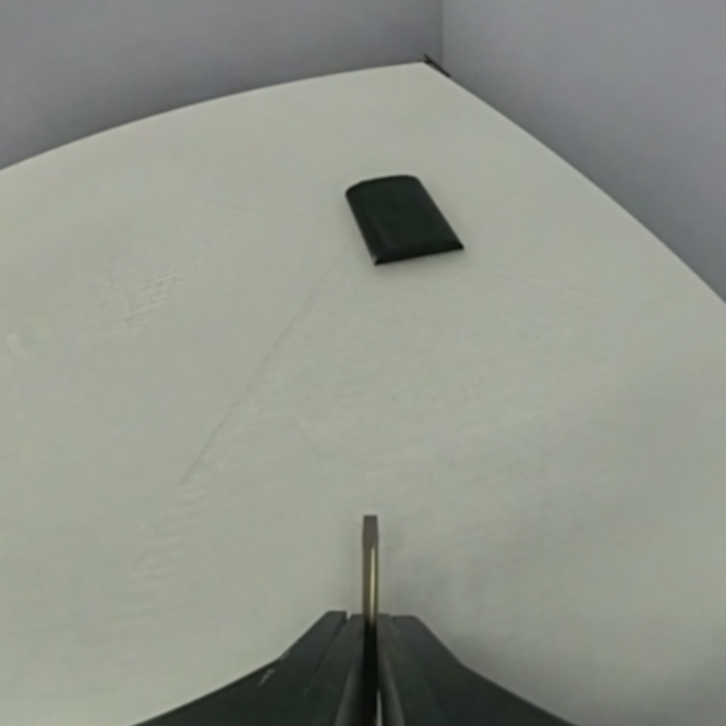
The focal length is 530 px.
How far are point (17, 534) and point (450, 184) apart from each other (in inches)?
9.91

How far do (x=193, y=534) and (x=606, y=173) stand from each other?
31.1cm

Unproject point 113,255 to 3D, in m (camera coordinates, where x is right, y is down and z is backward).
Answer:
(-0.127, -0.055, -0.248)

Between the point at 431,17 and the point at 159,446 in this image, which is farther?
the point at 431,17

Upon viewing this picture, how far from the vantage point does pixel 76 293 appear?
0.230 meters

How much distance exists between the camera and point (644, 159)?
0.265 m

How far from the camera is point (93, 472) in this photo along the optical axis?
163 mm

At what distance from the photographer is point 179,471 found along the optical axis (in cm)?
16.2

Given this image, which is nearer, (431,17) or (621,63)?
(621,63)

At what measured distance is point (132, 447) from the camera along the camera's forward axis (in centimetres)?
16.9

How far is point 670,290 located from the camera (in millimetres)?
202

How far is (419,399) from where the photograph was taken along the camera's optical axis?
0.573 ft

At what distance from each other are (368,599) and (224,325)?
0.133 metres

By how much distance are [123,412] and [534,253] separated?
7.12 inches

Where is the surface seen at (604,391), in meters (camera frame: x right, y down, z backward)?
(0.083, 0.010, -0.170)

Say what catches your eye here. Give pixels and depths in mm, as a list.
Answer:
- black battery cover (397, 227): 228 mm

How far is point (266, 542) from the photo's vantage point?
145mm

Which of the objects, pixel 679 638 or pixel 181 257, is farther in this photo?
pixel 181 257
